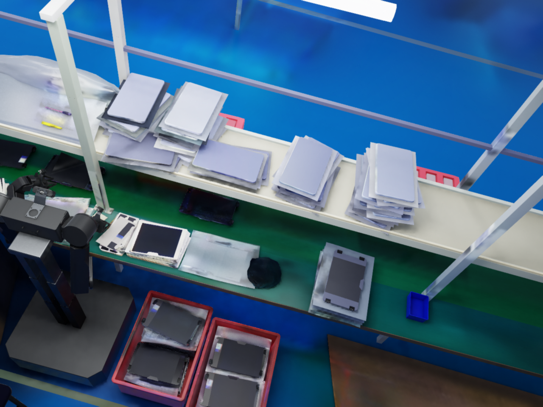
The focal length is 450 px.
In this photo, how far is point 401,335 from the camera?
2.520m

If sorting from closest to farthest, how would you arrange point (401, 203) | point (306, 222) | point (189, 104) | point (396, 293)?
point (401, 203), point (189, 104), point (396, 293), point (306, 222)

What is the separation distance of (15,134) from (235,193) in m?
1.185

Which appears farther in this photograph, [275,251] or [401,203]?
[275,251]

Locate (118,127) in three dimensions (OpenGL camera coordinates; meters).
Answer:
(-0.777, 0.386, -2.284)

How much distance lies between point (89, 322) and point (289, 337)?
1358 mm

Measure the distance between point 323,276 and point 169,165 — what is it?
3.433 ft

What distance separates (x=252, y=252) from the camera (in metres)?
2.672

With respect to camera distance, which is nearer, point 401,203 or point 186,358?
point 401,203

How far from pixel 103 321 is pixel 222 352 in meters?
0.791

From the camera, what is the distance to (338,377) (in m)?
3.118

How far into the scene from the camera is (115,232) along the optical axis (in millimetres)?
2572

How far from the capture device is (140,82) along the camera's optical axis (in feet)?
7.966

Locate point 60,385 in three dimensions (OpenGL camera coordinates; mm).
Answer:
(-1333, -1151, -2830)

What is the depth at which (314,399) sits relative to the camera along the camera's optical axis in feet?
9.894

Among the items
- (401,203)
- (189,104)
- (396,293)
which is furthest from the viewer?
(396,293)

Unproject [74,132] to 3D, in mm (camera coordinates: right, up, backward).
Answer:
(-1032, 371, -2352)

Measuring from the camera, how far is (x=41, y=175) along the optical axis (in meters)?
2.503

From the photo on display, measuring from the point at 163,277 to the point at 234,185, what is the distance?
4.435 feet

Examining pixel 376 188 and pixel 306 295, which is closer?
pixel 376 188

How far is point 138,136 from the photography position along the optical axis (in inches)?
90.84

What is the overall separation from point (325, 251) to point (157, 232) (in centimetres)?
98.4

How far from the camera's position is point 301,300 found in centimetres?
255.1
